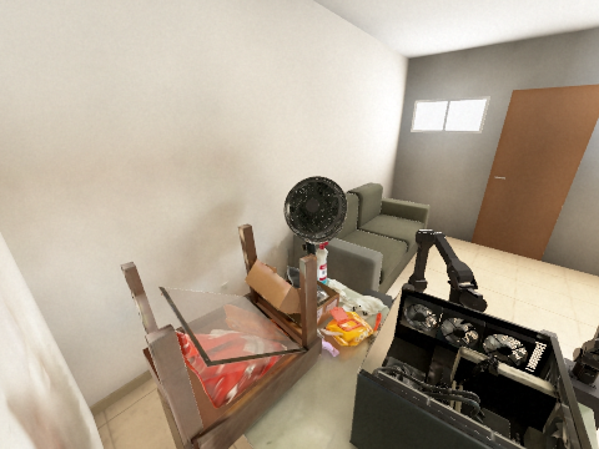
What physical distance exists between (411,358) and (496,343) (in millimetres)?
273

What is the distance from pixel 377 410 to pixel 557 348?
0.51 meters

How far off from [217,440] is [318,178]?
149.9 cm

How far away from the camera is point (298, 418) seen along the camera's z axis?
0.74m

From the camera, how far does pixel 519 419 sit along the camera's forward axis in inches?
24.17

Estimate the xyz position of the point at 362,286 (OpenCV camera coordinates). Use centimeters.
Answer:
(55.4, 54.2, 205.8)

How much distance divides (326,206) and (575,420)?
1.40 meters

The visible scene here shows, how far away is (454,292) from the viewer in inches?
34.08

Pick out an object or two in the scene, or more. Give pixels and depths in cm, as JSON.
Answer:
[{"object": "yellow wet wipes pack", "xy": [342, 318], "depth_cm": 105.9}, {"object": "glass side panel", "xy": [224, 338], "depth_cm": 69.1}, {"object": "large white cloth", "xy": [367, 306], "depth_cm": 118.2}, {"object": "dark curved cables", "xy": [457, 399], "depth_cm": 54.2}]

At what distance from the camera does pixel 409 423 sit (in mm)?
522

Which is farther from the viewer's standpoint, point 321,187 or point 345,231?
point 345,231

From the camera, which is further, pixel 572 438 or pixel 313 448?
pixel 313 448

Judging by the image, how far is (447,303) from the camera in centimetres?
79.9

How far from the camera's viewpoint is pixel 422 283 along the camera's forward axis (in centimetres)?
112.9

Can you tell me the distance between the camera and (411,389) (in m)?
0.55

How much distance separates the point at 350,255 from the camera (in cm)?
206.2

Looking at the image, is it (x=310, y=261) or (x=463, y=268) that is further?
(x=463, y=268)

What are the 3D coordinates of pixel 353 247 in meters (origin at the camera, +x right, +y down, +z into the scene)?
(0.500, 0.220, 2.153)
